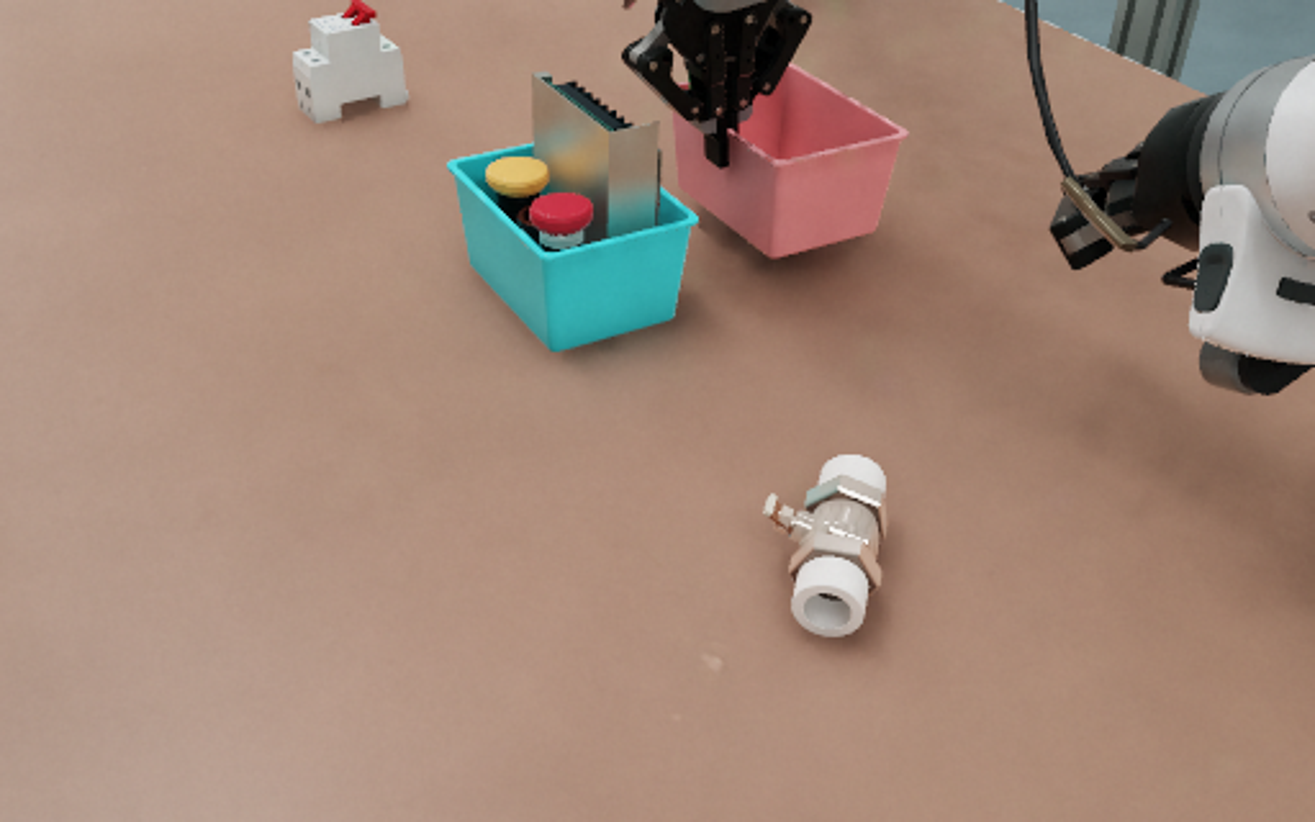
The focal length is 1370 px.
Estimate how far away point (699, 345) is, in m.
0.866
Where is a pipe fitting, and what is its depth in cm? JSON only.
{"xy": [848, 550], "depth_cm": 65.2}
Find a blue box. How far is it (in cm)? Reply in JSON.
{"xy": [633, 265], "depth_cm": 84.1}
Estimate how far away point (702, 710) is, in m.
0.620
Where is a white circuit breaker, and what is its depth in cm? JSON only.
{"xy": [373, 70], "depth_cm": 112.0}
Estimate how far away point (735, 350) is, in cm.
86.3
